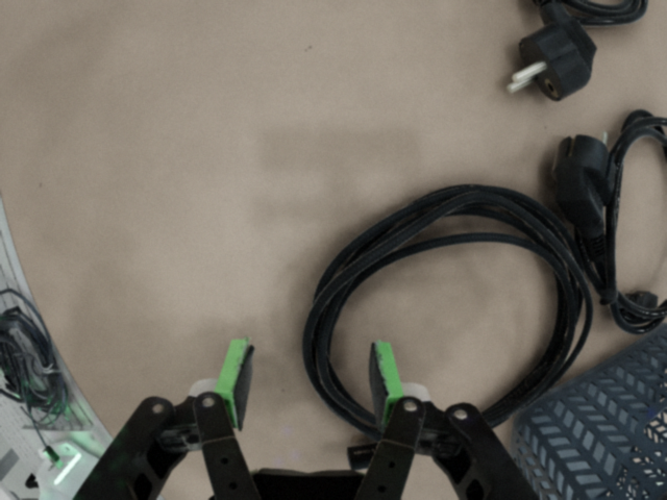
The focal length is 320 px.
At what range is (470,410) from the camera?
102mm

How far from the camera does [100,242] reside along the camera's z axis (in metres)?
0.152

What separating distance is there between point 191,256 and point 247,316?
43mm

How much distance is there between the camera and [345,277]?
0.127 metres

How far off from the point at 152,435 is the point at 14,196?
0.626 ft

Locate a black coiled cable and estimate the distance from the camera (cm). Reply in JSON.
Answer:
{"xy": [362, 260], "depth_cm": 12.5}

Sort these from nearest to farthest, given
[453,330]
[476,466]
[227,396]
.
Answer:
[476,466] → [227,396] → [453,330]

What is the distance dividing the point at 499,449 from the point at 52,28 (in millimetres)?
317

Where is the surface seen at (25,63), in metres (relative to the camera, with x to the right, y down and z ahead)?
(-0.206, -0.125, 0.120)

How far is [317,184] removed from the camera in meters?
0.151

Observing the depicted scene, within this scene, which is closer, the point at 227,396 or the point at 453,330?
the point at 227,396

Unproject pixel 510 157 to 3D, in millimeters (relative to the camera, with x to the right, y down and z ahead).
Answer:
(94, -49, 151)

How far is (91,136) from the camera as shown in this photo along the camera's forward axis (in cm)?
13.8

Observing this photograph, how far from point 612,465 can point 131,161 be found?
1.812 feet

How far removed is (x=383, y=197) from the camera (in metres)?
0.154

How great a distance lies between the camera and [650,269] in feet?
0.570

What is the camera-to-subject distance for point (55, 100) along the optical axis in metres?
0.130
